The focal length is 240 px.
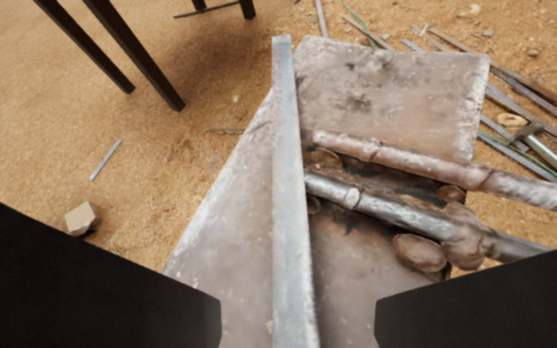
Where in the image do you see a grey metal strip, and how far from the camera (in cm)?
(289, 320), 9.8 cm

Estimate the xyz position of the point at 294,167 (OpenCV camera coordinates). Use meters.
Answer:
(0.010, -0.004, 0.142)

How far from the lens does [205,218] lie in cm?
16.3

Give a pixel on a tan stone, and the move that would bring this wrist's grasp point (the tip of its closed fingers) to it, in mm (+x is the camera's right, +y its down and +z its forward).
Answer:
(504, 123), offset (571, -171, 536)

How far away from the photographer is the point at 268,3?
1.066m

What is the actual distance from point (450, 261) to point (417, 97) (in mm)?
117

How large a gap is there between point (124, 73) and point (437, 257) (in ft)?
4.204

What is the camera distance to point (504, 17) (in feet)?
2.525

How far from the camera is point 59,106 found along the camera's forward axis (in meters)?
1.029

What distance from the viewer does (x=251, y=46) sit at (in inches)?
37.53

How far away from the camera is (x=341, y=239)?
0.142 m

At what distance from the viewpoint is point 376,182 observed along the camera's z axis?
0.499 ft

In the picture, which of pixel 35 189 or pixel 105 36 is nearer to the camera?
pixel 35 189

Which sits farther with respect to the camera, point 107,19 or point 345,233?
point 107,19

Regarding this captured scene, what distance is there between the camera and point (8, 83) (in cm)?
122.5

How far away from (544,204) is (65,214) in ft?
3.223

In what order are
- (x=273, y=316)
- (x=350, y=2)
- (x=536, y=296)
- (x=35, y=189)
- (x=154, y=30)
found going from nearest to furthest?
(x=536, y=296)
(x=273, y=316)
(x=35, y=189)
(x=350, y=2)
(x=154, y=30)

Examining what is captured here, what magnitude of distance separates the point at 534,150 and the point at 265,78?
2.557ft

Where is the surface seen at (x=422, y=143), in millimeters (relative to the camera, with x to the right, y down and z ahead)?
(95, -20, 156)
